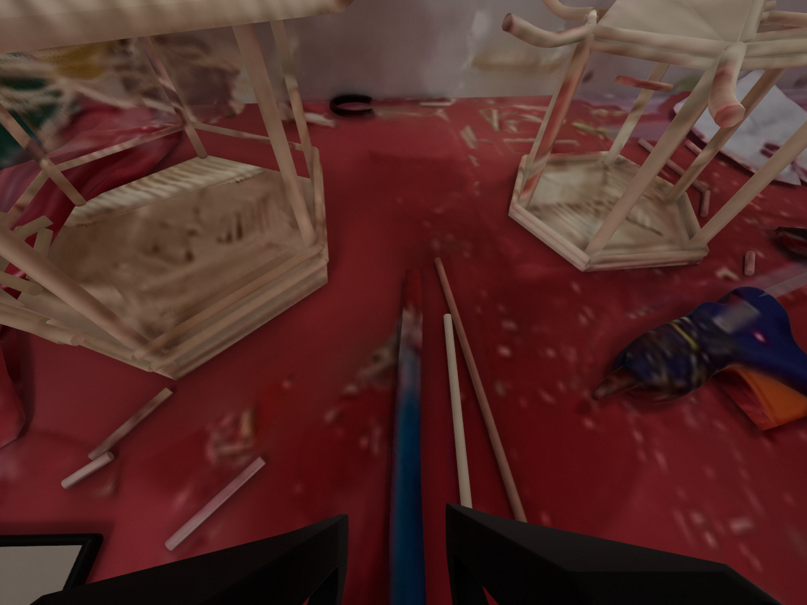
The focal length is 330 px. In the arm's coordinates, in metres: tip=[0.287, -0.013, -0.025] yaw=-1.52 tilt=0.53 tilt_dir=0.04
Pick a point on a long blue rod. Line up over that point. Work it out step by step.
Long blue rod: at (404, 528)
Spot straight below the gripper: (397, 534)
Gap right in the image ≈ 0.003 m
Gap up in the image ≈ 0.002 m
Image right, in the arm's axes = (cos(yaw), sin(yaw)) = (cos(-1.52), sin(-1.52)) = (0.051, -0.999)
Image up, in the arm's axes = (-sin(yaw), cos(yaw)) = (0.999, 0.051)
Move = gap right × image right + gap up × image up = 0.003 × (0.051, -0.999) + 0.002 × (0.999, 0.051) = (0.002, -0.003) m
New position = tip + move = (0.287, -0.013) + (0.002, -0.003) = (0.289, -0.016) m
Length of the move = √(0.002² + (-0.003)²) = 0.004 m
Lined up before moving (within 0.02 m)? 0.004 < 0.02, so yes
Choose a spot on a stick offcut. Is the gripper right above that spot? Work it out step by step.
Stick offcut: at (130, 422)
Spot straight below the gripper: (397, 534)
Gap right in the image ≈ -0.129 m
Gap up in the image ≈ 0.044 m
Image right, in the arm's axes = (cos(yaw), sin(yaw)) = (cos(-1.52), sin(-1.52)) = (0.051, -0.999)
Image up, in the arm's axes = (-sin(yaw), cos(yaw)) = (0.999, 0.051)
Move = gap right × image right + gap up × image up = -0.129 × (0.051, -0.999) + 0.044 × (0.999, 0.051) = (0.037, 0.131) m
New position = tip + move = (0.287, -0.013) + (0.037, 0.131) = (0.324, 0.118) m
Length of the move = √(0.037² + 0.131²) = 0.136 m
Lined up (within 0.02 m)? 0.136 ≥ 0.02, so no
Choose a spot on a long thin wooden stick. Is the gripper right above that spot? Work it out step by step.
Long thin wooden stick: at (461, 460)
Spot straight below the gripper: (397, 534)
Gap right in the image ≈ 0.028 m
Gap up in the image ≈ 0.028 m
Image right, in the arm's axes = (cos(yaw), sin(yaw)) = (cos(-1.52), sin(-1.52)) = (0.051, -0.999)
Image up, in the arm's axes = (-sin(yaw), cos(yaw)) = (0.999, 0.051)
Move = gap right × image right + gap up × image up = 0.028 × (0.051, -0.999) + 0.028 × (0.999, 0.051) = (0.029, -0.027) m
New position = tip + move = (0.287, -0.013) + (0.029, -0.027) = (0.316, -0.040) m
Length of the move = √(0.029² + (-0.027)²) = 0.040 m
Lined up (within 0.02 m)? 0.040 ≥ 0.02, so no
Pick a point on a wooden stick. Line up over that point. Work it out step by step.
Wooden stick: at (512, 492)
Spot straight below the gripper: (397, 534)
Gap right in the image ≈ 0.050 m
Gap up in the image ≈ 0.015 m
Image right, in the arm's axes = (cos(yaw), sin(yaw)) = (cos(-1.52), sin(-1.52)) = (0.051, -0.999)
Image up, in the arm's axes = (-sin(yaw), cos(yaw)) = (0.999, 0.051)
Move = gap right × image right + gap up × image up = 0.050 × (0.051, -0.999) + 0.015 × (0.999, 0.051) = (0.018, -0.049) m
New position = tip + move = (0.287, -0.013) + (0.018, -0.049) = (0.305, -0.062) m
Length of the move = √(0.018² + (-0.049)²) = 0.052 m
Lined up before moving (within 0.02 m)? 0.052 ≥ 0.02, so no
